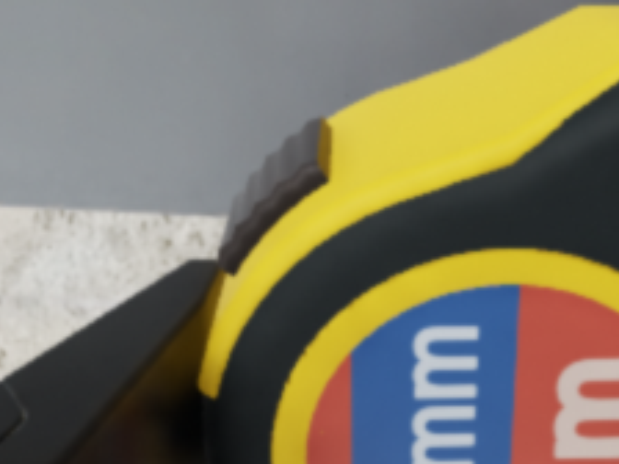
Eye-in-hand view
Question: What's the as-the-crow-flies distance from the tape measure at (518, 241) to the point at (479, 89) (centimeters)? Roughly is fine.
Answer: 2 centimeters

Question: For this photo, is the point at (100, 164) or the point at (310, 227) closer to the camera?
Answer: the point at (310, 227)

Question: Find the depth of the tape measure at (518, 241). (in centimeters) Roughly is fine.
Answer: 8 centimeters

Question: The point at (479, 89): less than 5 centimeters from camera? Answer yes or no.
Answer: no

